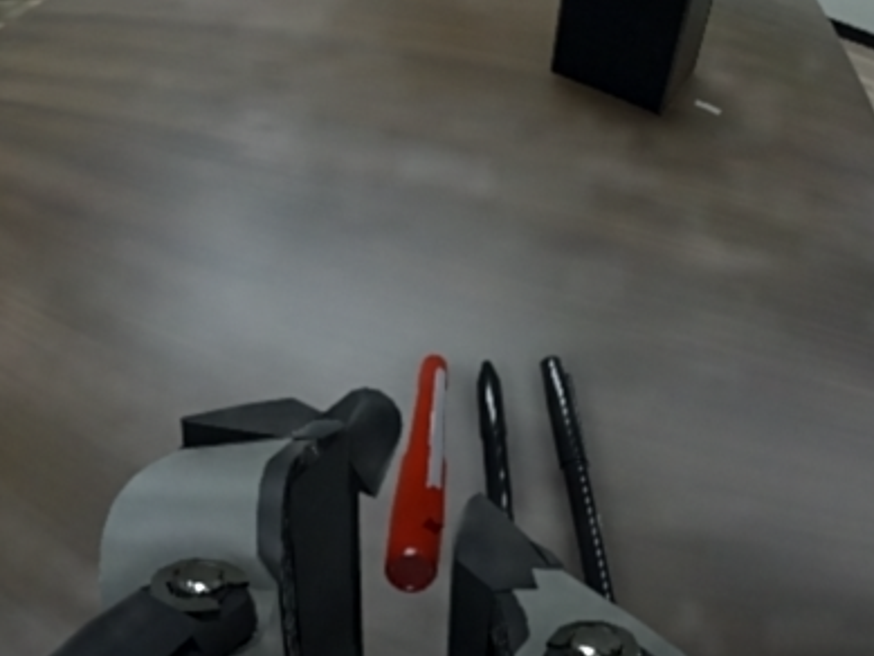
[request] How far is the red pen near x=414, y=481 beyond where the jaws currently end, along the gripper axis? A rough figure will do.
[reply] 2 centimeters
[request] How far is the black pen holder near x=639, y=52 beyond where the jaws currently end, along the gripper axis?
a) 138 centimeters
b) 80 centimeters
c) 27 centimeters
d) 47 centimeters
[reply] c)
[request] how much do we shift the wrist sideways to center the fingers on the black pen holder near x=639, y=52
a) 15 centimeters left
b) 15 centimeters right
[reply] b)
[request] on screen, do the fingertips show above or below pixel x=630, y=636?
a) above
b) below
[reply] a)
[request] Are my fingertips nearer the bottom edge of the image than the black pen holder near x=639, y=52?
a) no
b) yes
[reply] b)
